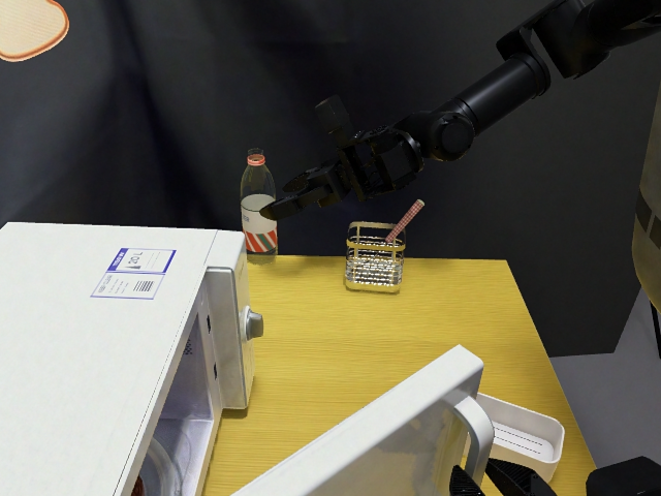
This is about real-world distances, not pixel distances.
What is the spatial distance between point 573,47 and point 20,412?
85.9 centimetres

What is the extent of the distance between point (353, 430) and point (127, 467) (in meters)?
0.170

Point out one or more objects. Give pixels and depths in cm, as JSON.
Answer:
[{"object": "silver wire basket", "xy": [377, 276], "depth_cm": 99.4}, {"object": "red checked utensil handle", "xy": [415, 208], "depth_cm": 95.8}]

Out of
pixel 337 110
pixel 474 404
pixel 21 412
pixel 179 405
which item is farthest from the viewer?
pixel 337 110

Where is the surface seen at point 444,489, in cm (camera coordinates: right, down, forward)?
(12.1, 25.5, 57.5)

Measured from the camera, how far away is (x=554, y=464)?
64.5 cm

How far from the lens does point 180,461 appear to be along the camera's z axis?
0.634 meters

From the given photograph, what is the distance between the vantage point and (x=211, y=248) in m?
0.636

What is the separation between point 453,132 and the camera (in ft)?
2.709

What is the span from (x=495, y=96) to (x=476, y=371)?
1.705ft

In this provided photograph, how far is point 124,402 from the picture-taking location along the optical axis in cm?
44.2

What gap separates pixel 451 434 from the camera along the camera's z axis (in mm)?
518

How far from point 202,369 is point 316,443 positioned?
258mm

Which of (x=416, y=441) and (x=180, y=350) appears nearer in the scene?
(x=416, y=441)

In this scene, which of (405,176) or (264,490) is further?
(405,176)

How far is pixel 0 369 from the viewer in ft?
1.533

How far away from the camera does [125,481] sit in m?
0.384

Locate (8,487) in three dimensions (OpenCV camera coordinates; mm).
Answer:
(-225, 167, 376)
